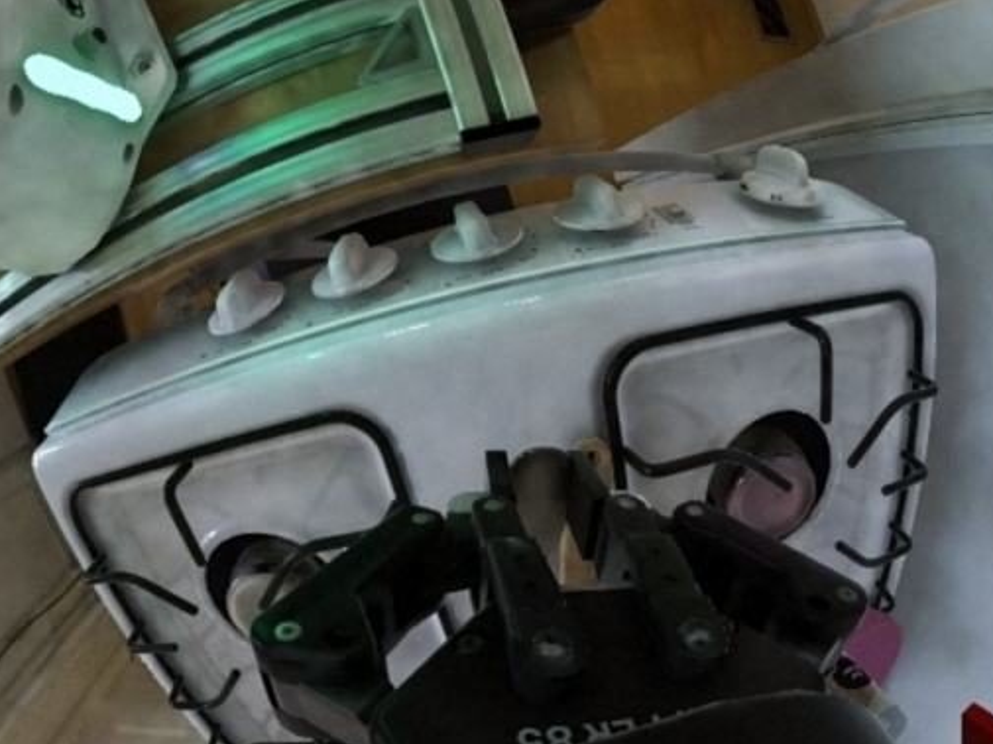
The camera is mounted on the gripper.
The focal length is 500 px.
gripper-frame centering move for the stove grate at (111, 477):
23.1 cm to the left, 3.6 cm down
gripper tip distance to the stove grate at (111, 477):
24.4 cm
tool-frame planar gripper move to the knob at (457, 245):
2.5 cm to the left, 8.0 cm up
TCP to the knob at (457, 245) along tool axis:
11.3 cm
